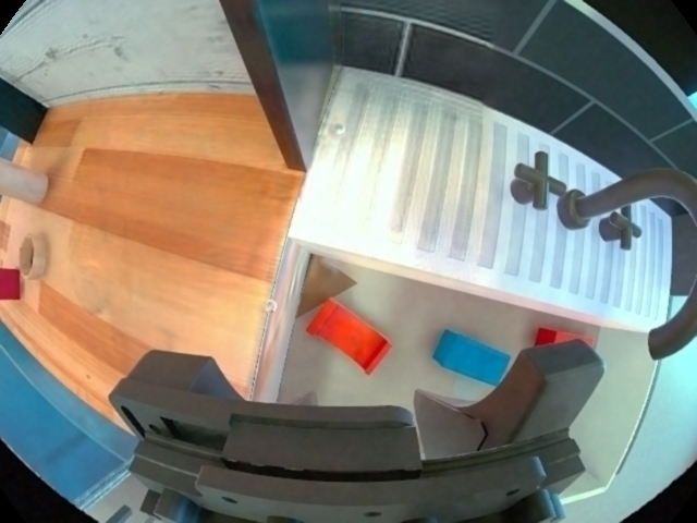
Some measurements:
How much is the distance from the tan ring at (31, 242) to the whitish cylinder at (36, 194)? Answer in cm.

4.4 centimetres

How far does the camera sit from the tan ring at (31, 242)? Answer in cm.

14.2 centimetres

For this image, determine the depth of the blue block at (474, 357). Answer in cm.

20.5 centimetres

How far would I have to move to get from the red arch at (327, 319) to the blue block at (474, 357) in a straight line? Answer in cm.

12.2 centimetres

